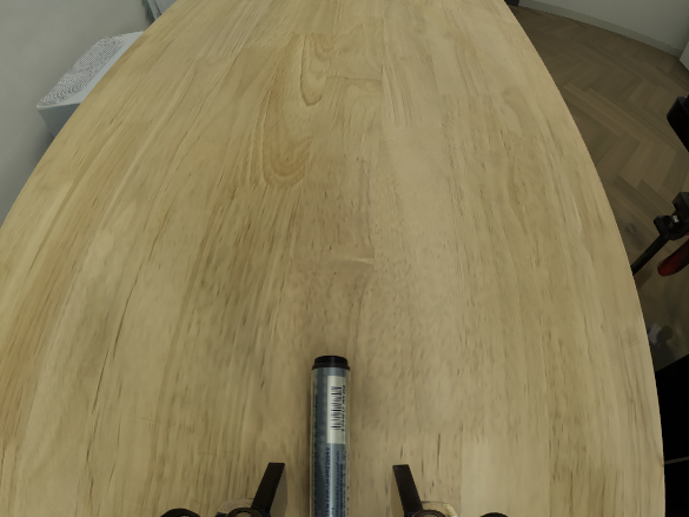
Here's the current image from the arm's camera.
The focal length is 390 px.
Is the spot at 597,329 at a shallower depth than the spot at 124,441?
A: No
B: Yes
=> A
Which lies at a shorter distance from the camera: the marker at pixel 325,472 or the spot at 522,180?
A: the marker at pixel 325,472
B: the spot at 522,180
=> A
The spot at 74,60: how much farther than the spot at 349,271?
A: 62.9 cm
B: 31.0 cm
=> A
What's the camera depth reading for the spot at 483,474?
A: 9.0 cm
B: 16.4 cm
C: 5.0 cm
D: 29.8 cm
=> B
need distance the marker at pixel 325,472 to the spot at 522,180
A: 23.7 cm
B: 15.2 cm
=> A
Find the distance between the spot at 416,344 and the camera.
A: 20.1 cm
B: 42.1 cm
=> A
Estimate, in the real 3D scene, the distance from the spot at 349,271 to the spot at 483,474.
A: 83.7 cm
B: 24.7 cm
C: 45.5 cm
D: 13.5 cm
=> D
